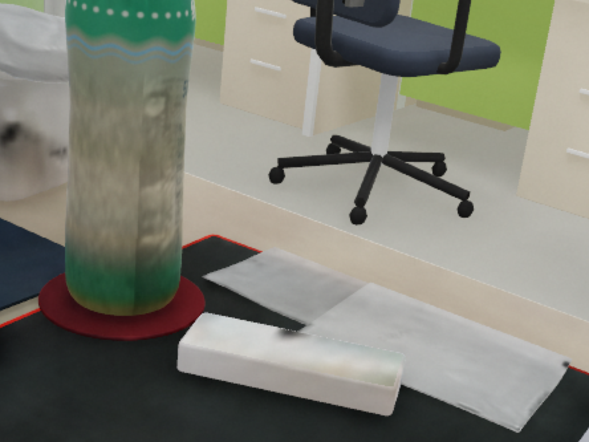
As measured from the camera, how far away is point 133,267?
1.631 feet

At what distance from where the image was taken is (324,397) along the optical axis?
1.505 feet

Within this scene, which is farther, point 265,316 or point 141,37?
point 265,316

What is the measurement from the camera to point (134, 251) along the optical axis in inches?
19.45

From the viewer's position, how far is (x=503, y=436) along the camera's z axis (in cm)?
44.9

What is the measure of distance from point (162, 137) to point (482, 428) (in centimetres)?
20.2

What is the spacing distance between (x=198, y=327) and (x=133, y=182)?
0.076 m

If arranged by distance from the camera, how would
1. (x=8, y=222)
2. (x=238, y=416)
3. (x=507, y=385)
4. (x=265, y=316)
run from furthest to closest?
(x=8, y=222) > (x=265, y=316) > (x=507, y=385) > (x=238, y=416)

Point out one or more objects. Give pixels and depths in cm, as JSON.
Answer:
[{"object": "small tissue", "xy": [319, 294], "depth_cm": 56.3}, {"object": "small white box", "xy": [297, 368], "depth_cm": 45.8}, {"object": "drink bottle", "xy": [131, 76], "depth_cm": 45.9}]

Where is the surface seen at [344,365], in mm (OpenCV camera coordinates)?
(23, 67, 464)

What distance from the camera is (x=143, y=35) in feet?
1.484

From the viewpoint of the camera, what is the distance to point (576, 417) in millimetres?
469

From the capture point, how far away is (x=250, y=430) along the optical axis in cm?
43.4

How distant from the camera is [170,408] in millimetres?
444

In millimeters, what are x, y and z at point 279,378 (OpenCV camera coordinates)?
(-7, 73, 461)

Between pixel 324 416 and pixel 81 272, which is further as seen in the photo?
pixel 81 272

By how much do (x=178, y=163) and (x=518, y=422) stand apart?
20.5cm

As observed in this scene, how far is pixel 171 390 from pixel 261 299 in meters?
0.105
